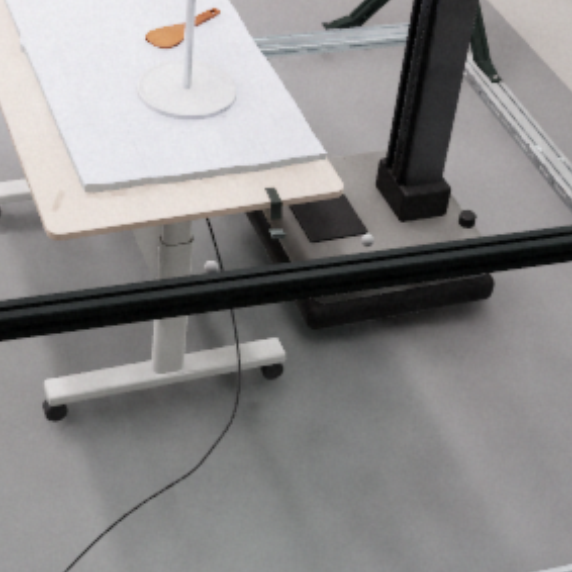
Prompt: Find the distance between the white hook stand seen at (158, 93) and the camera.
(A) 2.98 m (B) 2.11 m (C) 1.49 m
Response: A

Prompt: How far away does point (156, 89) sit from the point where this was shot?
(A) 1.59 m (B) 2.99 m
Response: B

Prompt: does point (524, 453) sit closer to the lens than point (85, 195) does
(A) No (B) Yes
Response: A

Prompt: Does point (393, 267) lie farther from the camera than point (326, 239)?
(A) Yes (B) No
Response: B

